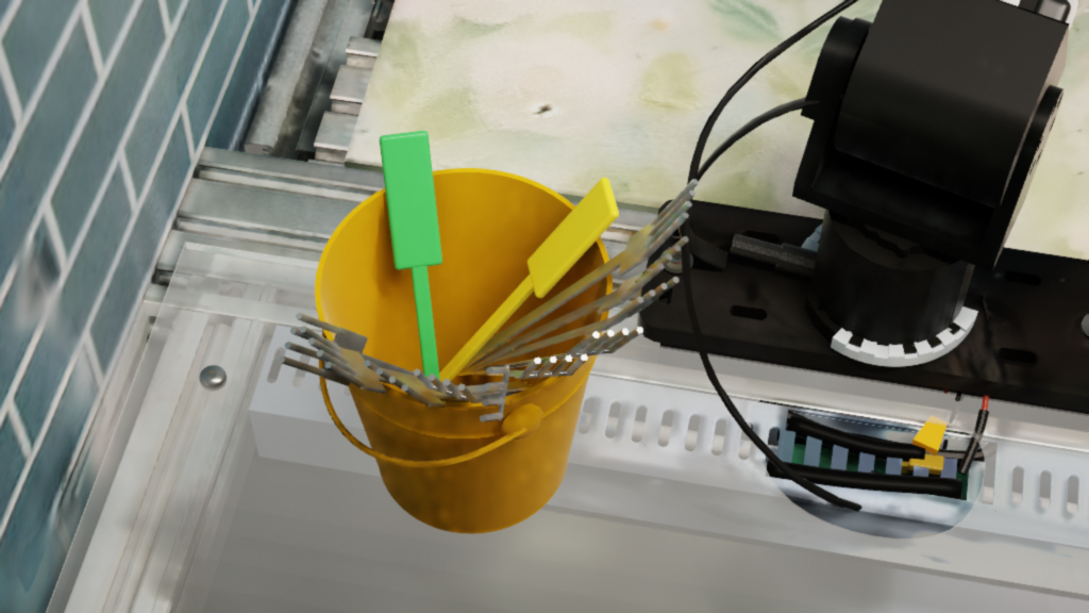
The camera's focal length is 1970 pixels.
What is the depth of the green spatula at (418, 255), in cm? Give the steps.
Actual size ≈ 1.8 cm
Opposite edges: (393, 259), (441, 253)
Size in the image = √((441 − 393)² + (259 − 253)²) = 48 px
Distance = focal length × actual size ÷ size in the image = 1970 × 1.8 ÷ 48 = 73.9 cm
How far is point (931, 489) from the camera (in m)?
0.787
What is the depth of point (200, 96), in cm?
87.4
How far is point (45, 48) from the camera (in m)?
0.686
